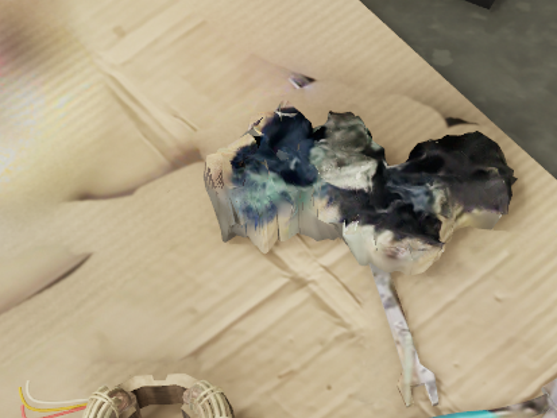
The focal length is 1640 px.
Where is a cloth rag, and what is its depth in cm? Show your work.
Pixel: (433, 194)
Edges: (205, 165), (508, 214)
Size in the image = √((508 − 205)² + (214 − 165)²) = 307 px
Real size ≈ 20.5 cm
Distance from the camera = focal length × real size / size in the image = 1640 × 20.5 / 307 = 109.5 cm
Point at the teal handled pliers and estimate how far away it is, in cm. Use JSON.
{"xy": [553, 401], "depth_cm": 105.9}
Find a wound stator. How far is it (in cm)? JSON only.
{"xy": [101, 415], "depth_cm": 99.0}
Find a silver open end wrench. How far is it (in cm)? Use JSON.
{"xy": [385, 282], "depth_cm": 110.5}
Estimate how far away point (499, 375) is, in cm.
107.8
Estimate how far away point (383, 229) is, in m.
1.082
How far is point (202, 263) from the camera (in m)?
1.119
